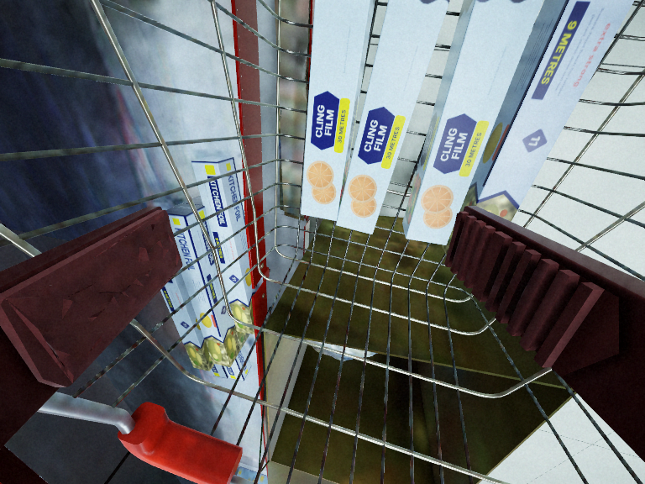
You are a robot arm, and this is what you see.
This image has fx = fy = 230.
(1) Is the cling film box near (336, 127) at less than 5.3 inches from the camera? Answer yes or no.
Solution: no
(2) Along the viewing direction, how far away is the shopping cart near (170, 450), in inches? Round it.
Solution: 7
(3) Is point (381, 146) in excess of 20 inches from the lens? Answer yes or no.
Solution: no
(4) Say the depth of point (521, 451). (Unit: inches) Round it.
Solution: 44
